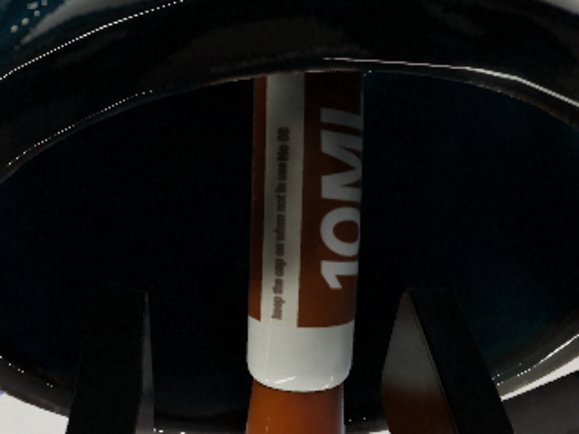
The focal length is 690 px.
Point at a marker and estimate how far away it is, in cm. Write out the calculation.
Position in the image: (286, 301)
Edges: (249, 228), (359, 231)
Size in pixels = √((359 − 249)² + (231 − 228)²) = 110 px
Physical size ≈ 1.7 cm
Depth = focal length × physical size ÷ size in pixels = 690 × 1.7 ÷ 110 = 10.7 cm
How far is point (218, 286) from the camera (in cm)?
13.6
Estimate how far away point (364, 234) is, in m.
0.137
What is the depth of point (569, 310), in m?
0.091
